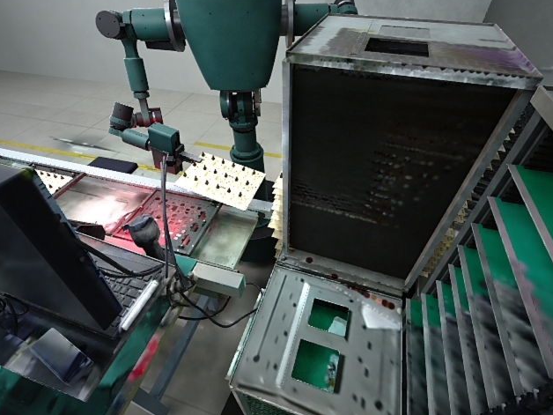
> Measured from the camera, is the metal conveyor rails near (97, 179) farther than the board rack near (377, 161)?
yes
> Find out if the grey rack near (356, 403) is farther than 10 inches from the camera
yes
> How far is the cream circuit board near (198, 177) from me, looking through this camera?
~31.6 inches
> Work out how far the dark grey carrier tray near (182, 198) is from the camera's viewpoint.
~38.8 inches
